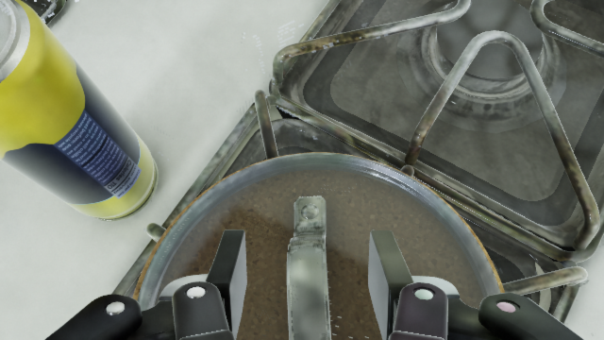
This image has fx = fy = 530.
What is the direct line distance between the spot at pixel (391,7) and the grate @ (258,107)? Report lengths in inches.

6.0 inches.

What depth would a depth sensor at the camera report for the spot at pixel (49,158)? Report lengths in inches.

9.3 inches.

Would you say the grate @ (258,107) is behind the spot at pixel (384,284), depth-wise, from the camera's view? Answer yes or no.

Yes.

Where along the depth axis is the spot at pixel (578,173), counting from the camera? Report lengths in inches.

10.8 inches.

